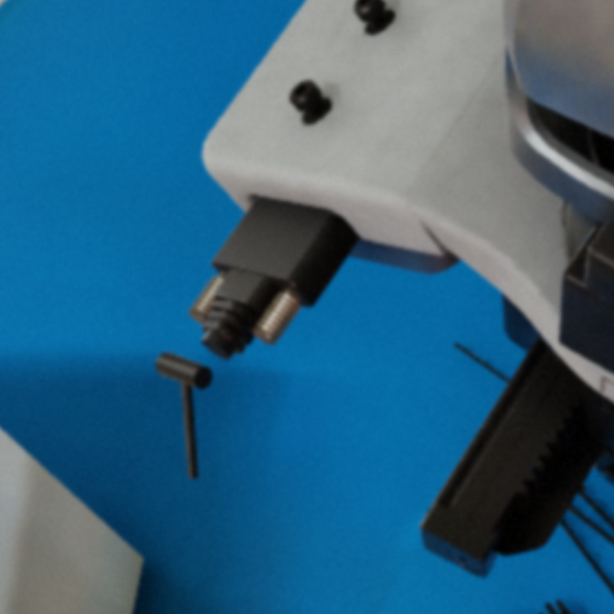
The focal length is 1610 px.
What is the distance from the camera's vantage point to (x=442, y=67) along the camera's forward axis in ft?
0.858

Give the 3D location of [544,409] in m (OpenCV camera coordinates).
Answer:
(0.039, 0.017, 0.266)

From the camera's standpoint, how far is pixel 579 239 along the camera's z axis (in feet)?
0.770

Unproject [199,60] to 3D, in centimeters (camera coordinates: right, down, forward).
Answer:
(-3.1, -7.1, 47.5)

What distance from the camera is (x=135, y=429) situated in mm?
411

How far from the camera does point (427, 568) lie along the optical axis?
362 mm

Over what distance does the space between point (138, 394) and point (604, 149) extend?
22.0 centimetres

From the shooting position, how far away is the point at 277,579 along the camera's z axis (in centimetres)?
37.3

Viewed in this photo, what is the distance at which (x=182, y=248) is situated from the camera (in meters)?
0.438

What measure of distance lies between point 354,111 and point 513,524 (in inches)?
2.89

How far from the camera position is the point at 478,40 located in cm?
26.2

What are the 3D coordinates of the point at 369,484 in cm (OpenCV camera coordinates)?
(1.5, 4.2, 37.9)

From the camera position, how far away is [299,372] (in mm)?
404

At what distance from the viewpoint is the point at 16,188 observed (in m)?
0.471

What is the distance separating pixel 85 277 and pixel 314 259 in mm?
189
